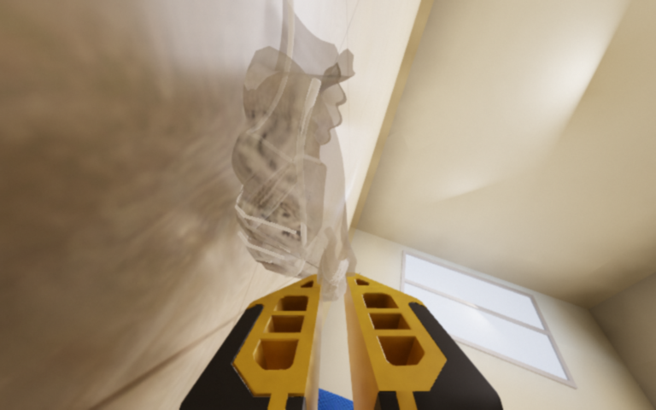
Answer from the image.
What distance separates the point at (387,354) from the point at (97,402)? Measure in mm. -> Approximately 111mm.
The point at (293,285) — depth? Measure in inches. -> Approximately 3.7in.
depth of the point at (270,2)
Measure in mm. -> Approximately 104mm.
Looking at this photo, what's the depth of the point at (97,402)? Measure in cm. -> Approximately 8.4cm.
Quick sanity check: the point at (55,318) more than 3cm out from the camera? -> Yes.
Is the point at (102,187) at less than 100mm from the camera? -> Yes.
